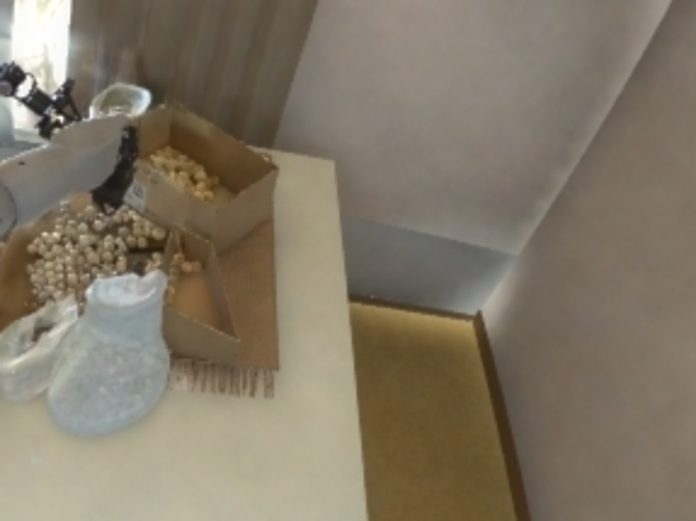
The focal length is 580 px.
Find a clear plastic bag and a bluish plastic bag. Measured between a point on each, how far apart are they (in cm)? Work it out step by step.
Clear plastic bag: at (15, 379), depth ≈ 91.9 cm
Bluish plastic bag: at (124, 316), depth ≈ 98.0 cm
Offset in the image plane ≈ 22.1 cm
Depth offset = 98.0 - 91.9 = 6.1 cm
Total distance = √(offset in the image plane² + depth offset²) = √(22.1² + 6.1²) = 22.9 cm
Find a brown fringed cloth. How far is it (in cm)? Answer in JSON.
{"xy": [243, 289], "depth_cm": 133.6}
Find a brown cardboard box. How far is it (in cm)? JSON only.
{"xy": [241, 214], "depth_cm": 136.8}
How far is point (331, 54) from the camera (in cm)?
168.9
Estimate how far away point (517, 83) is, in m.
1.756
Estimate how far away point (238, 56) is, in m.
1.596
